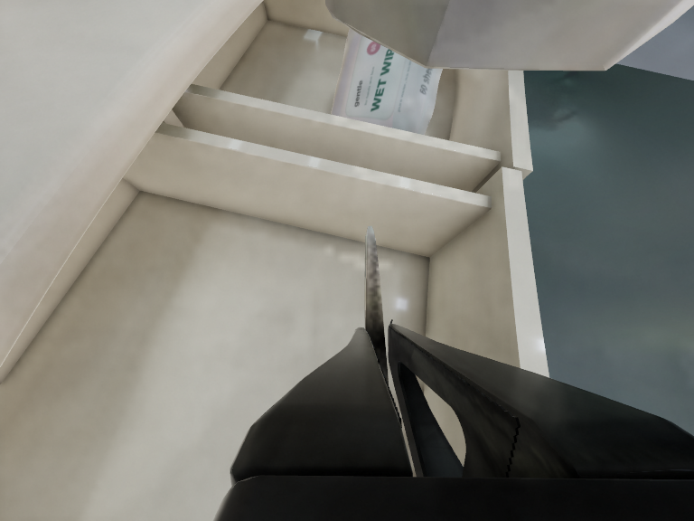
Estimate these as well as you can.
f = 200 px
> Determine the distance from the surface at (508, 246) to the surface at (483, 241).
2.4cm
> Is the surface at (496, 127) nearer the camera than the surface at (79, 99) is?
no
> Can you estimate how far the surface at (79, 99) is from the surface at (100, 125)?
1.9cm
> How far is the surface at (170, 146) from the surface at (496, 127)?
27.0cm
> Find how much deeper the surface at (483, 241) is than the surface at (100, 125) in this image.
4.8cm
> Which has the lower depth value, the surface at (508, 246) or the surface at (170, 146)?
the surface at (508, 246)
